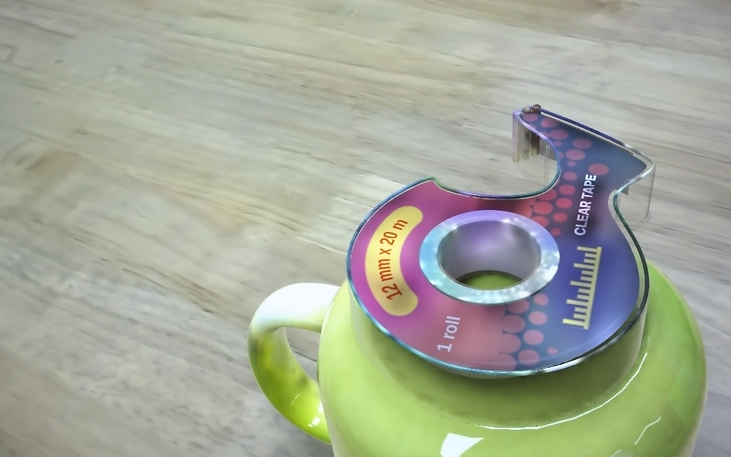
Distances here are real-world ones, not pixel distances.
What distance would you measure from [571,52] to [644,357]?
298 millimetres

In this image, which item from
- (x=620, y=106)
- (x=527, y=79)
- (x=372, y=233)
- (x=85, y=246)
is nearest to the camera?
(x=372, y=233)

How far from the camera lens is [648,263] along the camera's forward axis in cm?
19.3

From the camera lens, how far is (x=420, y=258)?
17.7cm

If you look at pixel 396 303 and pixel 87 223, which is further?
pixel 87 223

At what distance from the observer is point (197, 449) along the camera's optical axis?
0.884 ft

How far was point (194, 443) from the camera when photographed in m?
0.272

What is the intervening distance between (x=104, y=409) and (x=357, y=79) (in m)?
0.225

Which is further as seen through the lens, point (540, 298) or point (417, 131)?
point (417, 131)

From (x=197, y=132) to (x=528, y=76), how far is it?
171mm

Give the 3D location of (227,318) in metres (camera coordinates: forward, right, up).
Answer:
(0.314, -0.052, -0.034)

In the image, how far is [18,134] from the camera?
43.2cm

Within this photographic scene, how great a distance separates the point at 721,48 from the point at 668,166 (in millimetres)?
109

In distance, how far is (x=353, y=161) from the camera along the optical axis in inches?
15.08

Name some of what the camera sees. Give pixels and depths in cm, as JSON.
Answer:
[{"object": "tape dispenser", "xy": [592, 257], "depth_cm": 17.3}]

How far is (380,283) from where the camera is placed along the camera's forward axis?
0.174 metres

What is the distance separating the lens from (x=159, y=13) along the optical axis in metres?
0.528

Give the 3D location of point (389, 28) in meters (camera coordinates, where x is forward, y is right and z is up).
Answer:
(0.481, 0.014, 0.116)
